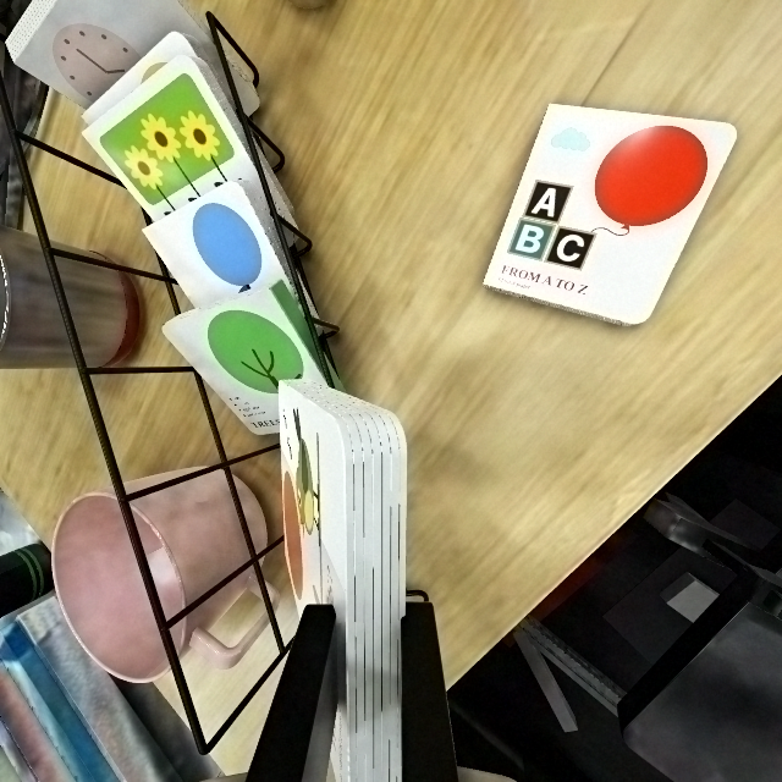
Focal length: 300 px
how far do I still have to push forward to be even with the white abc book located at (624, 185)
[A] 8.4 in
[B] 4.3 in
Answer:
B
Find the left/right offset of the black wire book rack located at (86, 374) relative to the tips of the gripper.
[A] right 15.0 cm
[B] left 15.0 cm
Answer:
B
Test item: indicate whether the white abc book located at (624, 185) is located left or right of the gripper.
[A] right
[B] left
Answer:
A
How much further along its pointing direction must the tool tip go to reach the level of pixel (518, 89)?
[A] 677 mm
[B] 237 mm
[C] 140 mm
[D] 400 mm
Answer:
C
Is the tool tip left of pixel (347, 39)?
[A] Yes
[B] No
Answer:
B
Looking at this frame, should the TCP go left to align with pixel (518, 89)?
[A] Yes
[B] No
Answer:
B
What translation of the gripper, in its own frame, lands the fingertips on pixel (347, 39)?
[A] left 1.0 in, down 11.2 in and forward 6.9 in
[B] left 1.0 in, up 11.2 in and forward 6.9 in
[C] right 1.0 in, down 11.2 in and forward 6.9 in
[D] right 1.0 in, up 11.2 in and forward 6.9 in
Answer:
B
